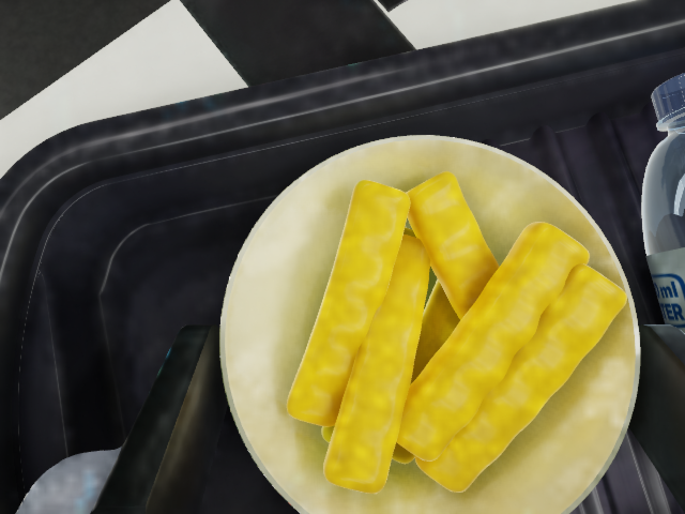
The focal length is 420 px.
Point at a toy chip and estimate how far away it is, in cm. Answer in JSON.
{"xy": [379, 367], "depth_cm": 8.4}
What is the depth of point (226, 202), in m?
0.123
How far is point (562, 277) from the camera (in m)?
0.078
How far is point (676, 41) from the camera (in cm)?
10.5
